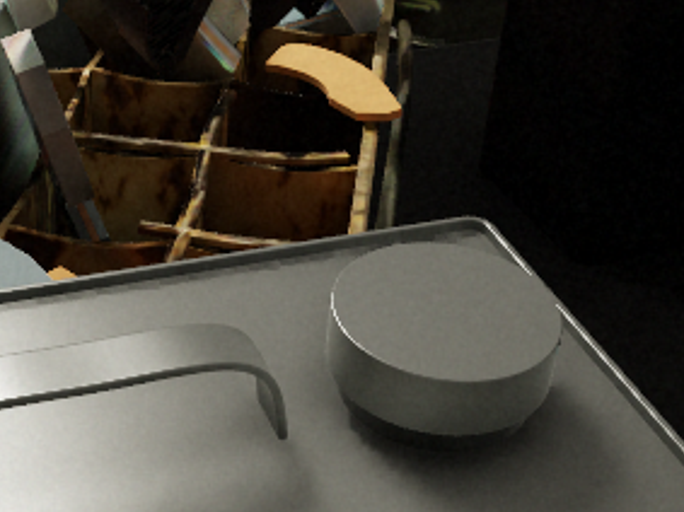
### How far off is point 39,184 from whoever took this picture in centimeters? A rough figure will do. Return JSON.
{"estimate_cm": 60}

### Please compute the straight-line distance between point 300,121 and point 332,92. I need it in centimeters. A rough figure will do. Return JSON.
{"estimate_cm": 3}

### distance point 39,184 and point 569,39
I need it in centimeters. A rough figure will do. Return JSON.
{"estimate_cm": 43}

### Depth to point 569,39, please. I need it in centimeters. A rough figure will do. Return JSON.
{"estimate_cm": 90}

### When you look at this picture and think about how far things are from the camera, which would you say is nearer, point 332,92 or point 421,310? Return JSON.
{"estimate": "point 421,310"}

